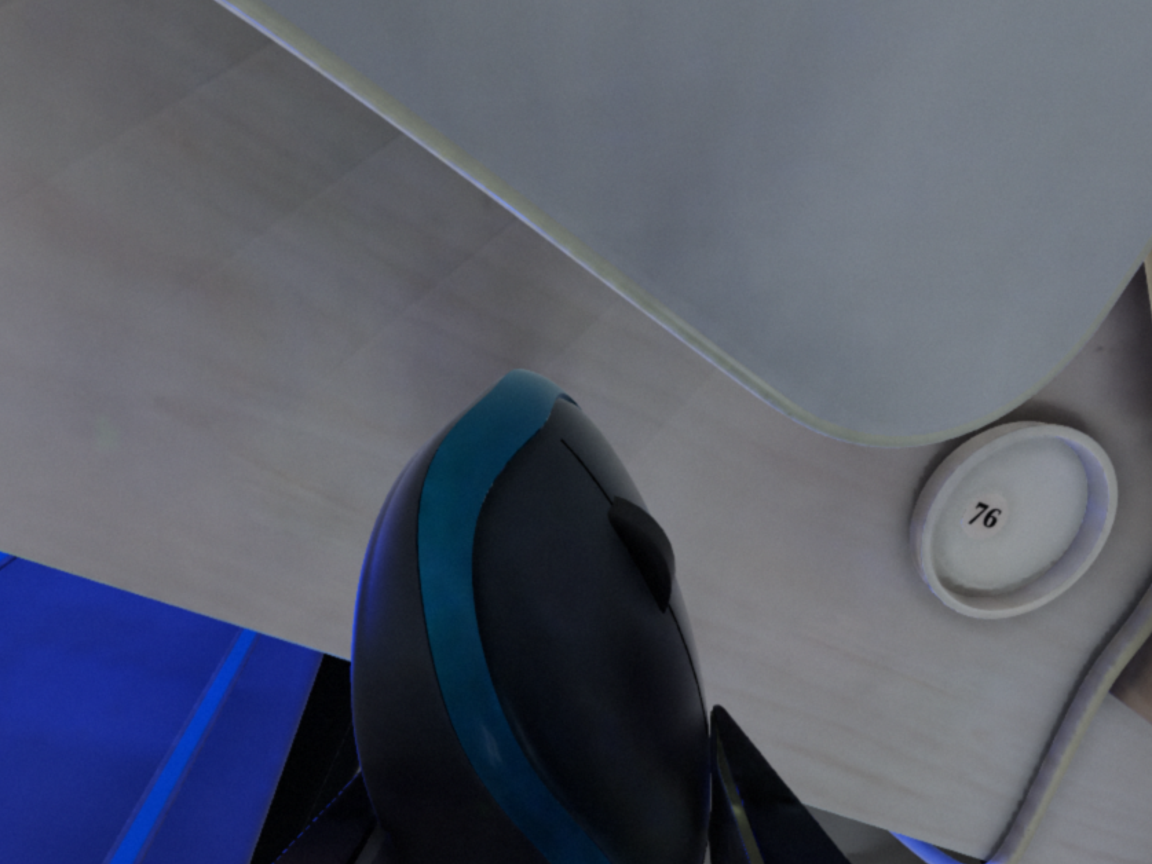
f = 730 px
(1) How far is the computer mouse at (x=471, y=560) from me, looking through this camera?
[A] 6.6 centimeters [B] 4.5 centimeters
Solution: A
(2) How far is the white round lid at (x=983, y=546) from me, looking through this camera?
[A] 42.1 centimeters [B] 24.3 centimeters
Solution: B
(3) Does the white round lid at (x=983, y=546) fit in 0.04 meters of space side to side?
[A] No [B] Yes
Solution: A
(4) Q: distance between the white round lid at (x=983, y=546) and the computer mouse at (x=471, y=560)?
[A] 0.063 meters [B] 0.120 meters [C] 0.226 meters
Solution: C
